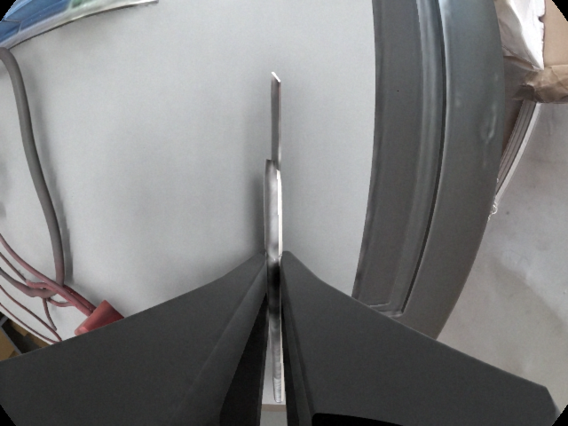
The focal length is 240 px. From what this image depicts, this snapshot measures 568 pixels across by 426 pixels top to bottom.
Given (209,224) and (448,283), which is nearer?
(209,224)

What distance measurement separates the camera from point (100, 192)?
75 mm

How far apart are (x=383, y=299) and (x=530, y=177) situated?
26.53 inches

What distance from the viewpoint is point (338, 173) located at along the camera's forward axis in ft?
0.242

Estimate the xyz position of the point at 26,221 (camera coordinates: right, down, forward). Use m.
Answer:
(-0.155, 0.005, 0.081)

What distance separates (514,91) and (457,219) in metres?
0.699

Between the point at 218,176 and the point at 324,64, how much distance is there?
4.9cm

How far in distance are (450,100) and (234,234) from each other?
0.349 feet

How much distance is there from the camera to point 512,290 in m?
0.396

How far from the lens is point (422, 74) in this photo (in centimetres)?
7.4

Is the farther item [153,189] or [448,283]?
[448,283]

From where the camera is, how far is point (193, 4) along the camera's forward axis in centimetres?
5.1

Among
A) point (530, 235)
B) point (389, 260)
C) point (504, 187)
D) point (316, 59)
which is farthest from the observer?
point (504, 187)

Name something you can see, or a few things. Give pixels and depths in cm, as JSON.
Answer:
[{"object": "long dark cable", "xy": [27, 137], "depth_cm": 5.3}]

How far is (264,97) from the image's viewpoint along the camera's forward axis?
6.5cm

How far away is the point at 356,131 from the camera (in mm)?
69

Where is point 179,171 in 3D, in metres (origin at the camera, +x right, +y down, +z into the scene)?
(-0.035, -0.014, 0.073)

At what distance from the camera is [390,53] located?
0.235 ft
